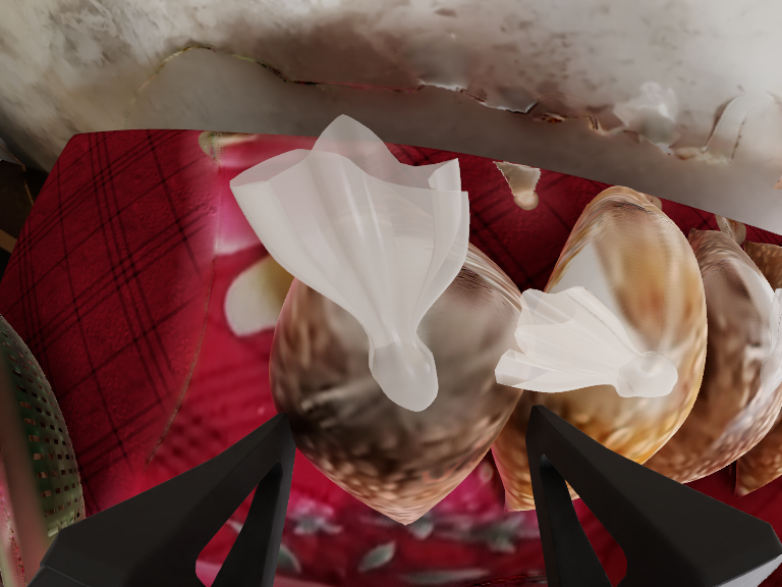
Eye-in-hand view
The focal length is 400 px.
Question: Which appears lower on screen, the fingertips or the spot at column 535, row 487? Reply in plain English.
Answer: The spot at column 535, row 487 is lower in the shot.

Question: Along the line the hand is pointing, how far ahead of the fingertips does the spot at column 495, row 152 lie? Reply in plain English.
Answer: The forward distance from the fingertips along the gripper's axis to the spot at column 495, row 152 is 373 millimetres.

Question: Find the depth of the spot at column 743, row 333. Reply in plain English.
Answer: The distance from the camera to the spot at column 743, row 333 is 103 millimetres.

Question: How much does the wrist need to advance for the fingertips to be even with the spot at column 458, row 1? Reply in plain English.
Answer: The fingertips would come level with the spot at column 458, row 1 after a forward move of 258 millimetres.

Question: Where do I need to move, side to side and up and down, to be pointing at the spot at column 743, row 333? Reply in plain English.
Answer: Depth aside, aligning with the spot at column 743, row 333 needs a move of 119 millimetres to the right and 27 millimetres up.

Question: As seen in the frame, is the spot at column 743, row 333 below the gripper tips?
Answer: No.

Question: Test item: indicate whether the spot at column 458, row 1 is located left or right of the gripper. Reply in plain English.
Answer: Aligning the TCP with the spot at column 458, row 1 requires a shift to the right.

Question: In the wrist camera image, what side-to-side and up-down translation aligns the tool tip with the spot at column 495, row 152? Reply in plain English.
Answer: The horizontal and vertical correction to target the spot at column 495, row 152 is 98 millimetres to the right and 49 millimetres up.

